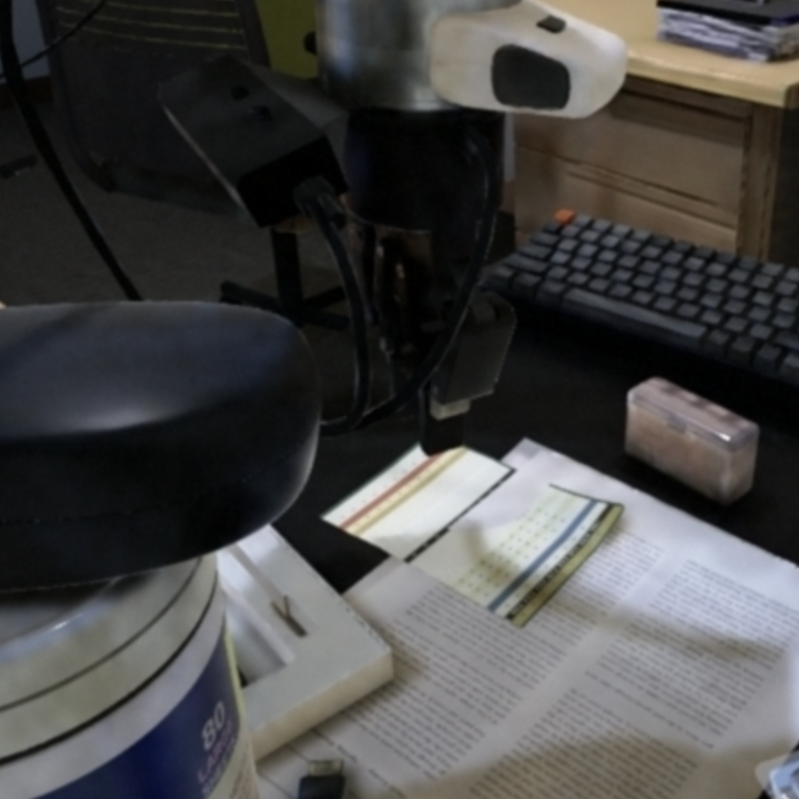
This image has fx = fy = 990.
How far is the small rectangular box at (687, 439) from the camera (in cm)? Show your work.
Physical span ≈ 8.4 cm
Opposite edges: (627, 409), (752, 472)
Apparent span = sqrt((752 - 627)^2 + (472 - 409)^2) = 140 px
Distance from the camera = focal length * physical span / apparent span = 990 * 8.4 / 140 = 59.4 cm
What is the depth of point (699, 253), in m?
0.782
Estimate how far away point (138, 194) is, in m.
1.858
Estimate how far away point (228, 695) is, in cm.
27.7
